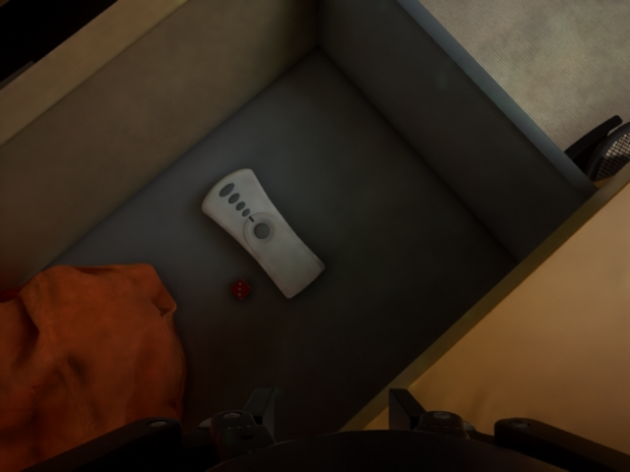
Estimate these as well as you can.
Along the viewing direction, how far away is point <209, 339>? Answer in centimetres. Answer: Looks like 42 cm.
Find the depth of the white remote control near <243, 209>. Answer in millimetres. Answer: About 403 mm from the camera.
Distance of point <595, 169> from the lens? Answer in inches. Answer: Close to 21 in.
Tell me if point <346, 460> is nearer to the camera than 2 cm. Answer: no
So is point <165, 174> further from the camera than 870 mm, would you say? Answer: no
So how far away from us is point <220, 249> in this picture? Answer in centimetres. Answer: The depth is 43 cm.
